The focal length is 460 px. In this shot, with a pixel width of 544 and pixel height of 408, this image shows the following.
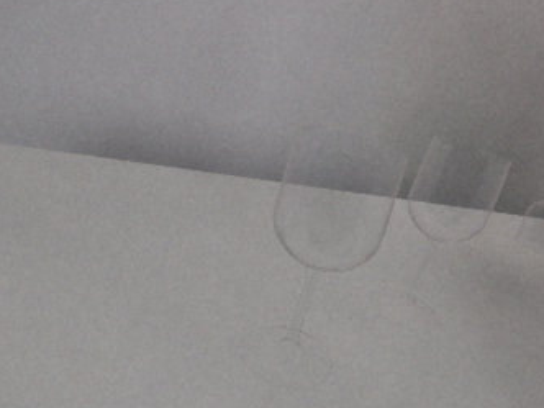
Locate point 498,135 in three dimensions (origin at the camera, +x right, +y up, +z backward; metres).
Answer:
(0.458, 0.136, -0.898)

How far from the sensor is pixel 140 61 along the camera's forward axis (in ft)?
2.148

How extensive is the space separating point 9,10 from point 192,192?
0.314 meters

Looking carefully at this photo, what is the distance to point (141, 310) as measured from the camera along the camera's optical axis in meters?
0.280

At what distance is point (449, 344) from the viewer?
31.6cm

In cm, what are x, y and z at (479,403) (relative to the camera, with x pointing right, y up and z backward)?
(12.9, -12.4, -26.0)

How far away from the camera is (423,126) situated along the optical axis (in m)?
0.833

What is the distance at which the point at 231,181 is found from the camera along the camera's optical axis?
1.741 feet

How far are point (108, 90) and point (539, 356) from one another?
588 mm

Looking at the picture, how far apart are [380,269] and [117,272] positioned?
0.220 meters

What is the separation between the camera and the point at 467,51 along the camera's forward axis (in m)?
0.798

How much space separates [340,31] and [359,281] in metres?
0.463

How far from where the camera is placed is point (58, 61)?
2.063 feet

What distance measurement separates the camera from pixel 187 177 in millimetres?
506

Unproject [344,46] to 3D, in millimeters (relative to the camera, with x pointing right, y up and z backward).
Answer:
(116, 232, -729)

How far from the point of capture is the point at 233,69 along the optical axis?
27.30 inches
